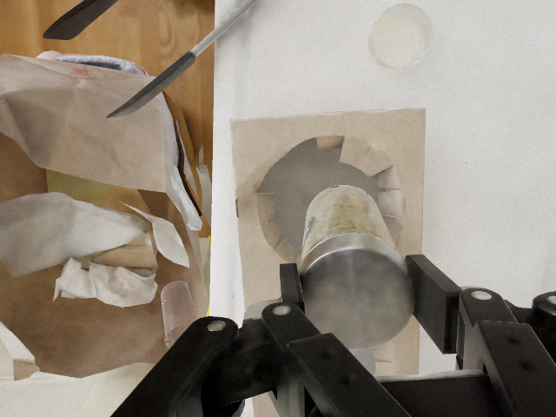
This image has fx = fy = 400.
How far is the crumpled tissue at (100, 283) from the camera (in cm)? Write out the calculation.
Actual size ≈ 12.5 cm
Edge pixels: (55, 278), (156, 290)
Size in the image = √((156 - 55)² + (290 - 278)²) = 102 px
Distance from the camera = focal length × actual size / size in the image = 400 × 12.5 / 102 = 49.0 cm
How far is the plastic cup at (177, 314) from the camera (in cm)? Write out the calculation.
Actual size ≈ 4.1 cm
Edge pixels: (163, 315), (194, 313)
Size in the image = √((194 - 163)² + (315 - 313)²) = 31 px
Distance from the camera = focal length × actual size / size in the image = 400 × 4.1 / 31 = 52.9 cm
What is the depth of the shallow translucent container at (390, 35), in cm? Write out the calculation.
Actual size ≈ 4.3 cm
Edge pixels: (368, 36), (433, 36)
Size in the image = 433 - 368 = 65 px
Distance from the camera = focal length × actual size / size in the image = 400 × 4.3 / 65 = 26.5 cm
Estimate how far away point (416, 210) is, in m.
0.230
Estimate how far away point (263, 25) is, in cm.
27.6
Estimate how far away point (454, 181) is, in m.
0.307
